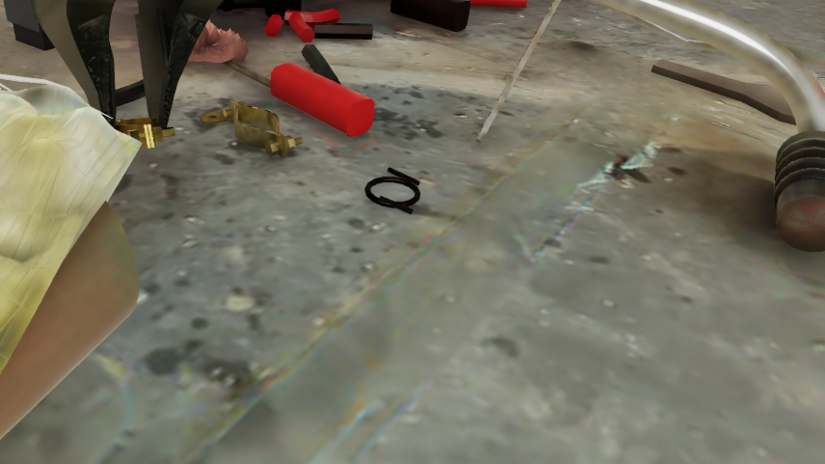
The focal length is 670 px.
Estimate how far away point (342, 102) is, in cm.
41.5
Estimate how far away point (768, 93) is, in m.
0.518
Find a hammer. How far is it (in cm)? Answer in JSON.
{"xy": [444, 2], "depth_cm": 61.3}
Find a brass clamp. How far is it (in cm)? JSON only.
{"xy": [272, 145], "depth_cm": 39.2}
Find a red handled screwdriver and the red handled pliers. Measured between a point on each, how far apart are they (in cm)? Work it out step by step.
Red handled screwdriver: pixel (347, 101), depth ~ 41.4 cm
Red handled pliers: pixel (320, 25), depth ~ 58.6 cm
Offset in the image plane ~ 9.2 cm
Depth offset = 58.6 - 41.4 = 17.2 cm
Straight-line distance = sqrt(offset in the image plane**2 + depth offset**2) = sqrt(9.2**2 + 17.2**2) = 19.5 cm
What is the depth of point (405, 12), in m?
0.646
